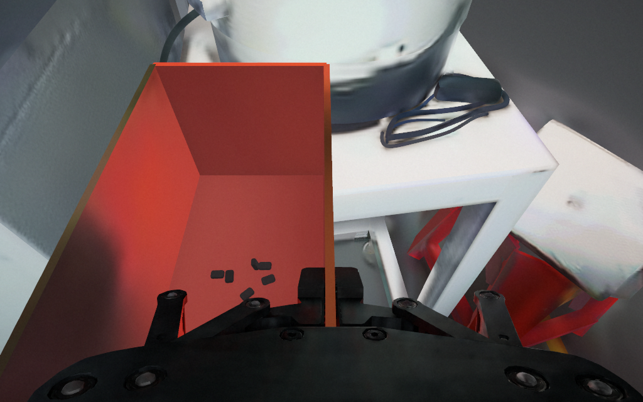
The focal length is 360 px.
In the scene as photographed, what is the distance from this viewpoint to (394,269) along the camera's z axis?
0.877 metres

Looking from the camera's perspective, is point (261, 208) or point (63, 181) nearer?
point (261, 208)

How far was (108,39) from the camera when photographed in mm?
495

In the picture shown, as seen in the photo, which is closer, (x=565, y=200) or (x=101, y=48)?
(x=101, y=48)

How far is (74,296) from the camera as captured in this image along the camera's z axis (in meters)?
0.120

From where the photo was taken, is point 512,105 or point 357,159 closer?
point 357,159

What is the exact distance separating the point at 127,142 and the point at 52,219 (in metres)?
0.286

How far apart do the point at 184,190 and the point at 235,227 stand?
38 mm

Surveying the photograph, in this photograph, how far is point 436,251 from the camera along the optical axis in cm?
92.4

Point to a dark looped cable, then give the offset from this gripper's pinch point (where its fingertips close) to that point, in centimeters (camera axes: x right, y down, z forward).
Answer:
(454, 84), offset (12.9, -14.6, 23.2)

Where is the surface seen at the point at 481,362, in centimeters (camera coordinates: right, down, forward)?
(2.7, 2.7, 6.1)

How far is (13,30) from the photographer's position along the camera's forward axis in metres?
0.351

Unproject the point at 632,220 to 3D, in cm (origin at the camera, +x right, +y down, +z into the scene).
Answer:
(56.5, 3.5, 64.8)

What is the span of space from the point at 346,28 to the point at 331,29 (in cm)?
1.1

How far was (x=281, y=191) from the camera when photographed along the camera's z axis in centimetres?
23.6

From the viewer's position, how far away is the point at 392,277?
864mm

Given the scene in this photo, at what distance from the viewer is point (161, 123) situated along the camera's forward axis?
186 mm

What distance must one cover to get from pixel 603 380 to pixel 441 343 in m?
0.024
